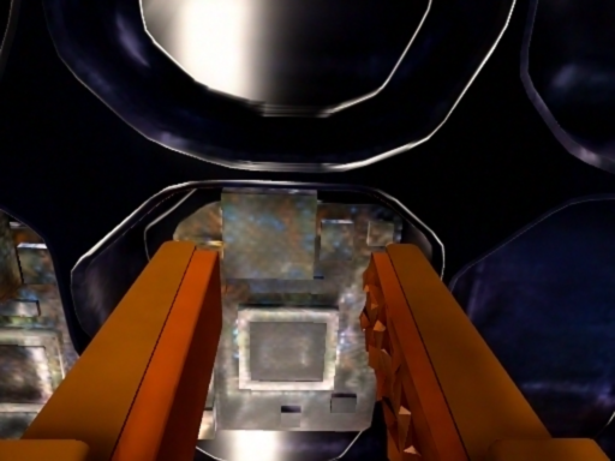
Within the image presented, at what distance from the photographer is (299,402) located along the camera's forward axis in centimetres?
9.7

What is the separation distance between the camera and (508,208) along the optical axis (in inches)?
2.49

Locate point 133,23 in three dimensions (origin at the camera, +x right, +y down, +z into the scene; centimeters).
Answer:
(-2.4, -2.9, 6.6)

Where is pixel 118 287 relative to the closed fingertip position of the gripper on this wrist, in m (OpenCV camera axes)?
(-0.028, 0.001, 0.011)

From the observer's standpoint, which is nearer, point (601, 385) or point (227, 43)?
point (227, 43)

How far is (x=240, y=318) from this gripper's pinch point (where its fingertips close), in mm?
22

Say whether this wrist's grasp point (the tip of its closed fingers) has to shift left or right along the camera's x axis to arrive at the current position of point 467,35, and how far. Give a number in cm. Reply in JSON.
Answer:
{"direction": "right", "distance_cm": 2.2}

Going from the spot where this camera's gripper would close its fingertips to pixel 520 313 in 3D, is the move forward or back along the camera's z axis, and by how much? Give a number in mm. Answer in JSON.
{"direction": "forward", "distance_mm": 26}

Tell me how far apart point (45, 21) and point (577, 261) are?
0.090m

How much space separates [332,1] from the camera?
0.067 meters

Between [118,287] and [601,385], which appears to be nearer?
[118,287]

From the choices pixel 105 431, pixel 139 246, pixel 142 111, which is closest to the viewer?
pixel 105 431

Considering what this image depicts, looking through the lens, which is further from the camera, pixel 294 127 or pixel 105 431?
pixel 294 127

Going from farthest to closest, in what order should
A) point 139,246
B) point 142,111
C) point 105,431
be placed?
1. point 139,246
2. point 142,111
3. point 105,431

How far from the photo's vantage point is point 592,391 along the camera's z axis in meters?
0.101

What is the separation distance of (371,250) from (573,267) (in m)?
0.038

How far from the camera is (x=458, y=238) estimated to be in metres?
0.065

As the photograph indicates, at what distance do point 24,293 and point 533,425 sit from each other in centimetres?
8.1

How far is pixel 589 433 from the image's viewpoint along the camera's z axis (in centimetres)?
10.7

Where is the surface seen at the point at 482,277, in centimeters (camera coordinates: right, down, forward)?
(3.2, 0.9, 8.8)

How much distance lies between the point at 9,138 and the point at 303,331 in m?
0.054

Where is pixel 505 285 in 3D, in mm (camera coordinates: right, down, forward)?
(37, 10, 89)

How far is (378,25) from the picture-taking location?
6.8cm

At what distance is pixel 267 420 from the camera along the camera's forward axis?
0.323ft

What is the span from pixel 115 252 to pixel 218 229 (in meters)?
0.016

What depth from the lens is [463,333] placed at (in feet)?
0.154

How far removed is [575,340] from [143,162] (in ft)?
0.287
